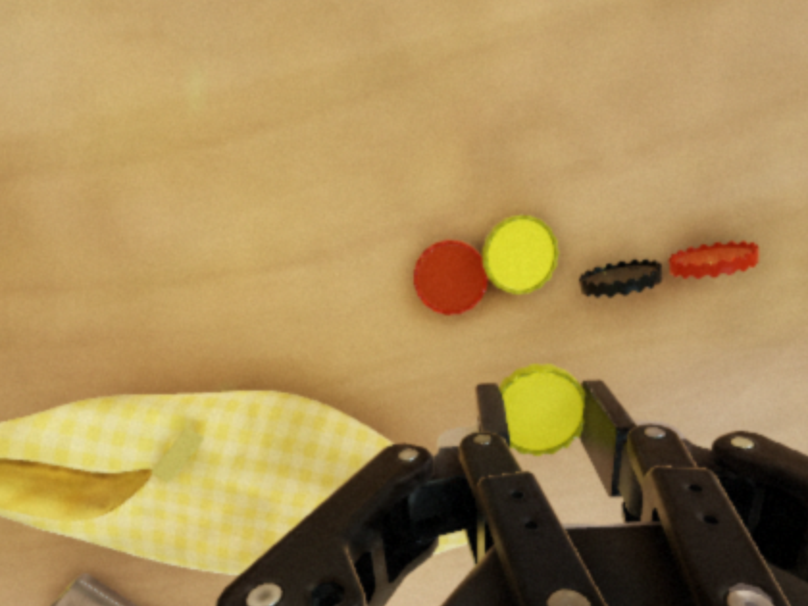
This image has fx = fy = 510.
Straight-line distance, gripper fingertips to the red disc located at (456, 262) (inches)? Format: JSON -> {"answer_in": 3.0}
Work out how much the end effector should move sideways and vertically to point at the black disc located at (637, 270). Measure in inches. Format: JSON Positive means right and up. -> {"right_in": 1.8, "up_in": 1.5}
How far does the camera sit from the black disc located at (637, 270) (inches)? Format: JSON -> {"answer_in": 8.1}
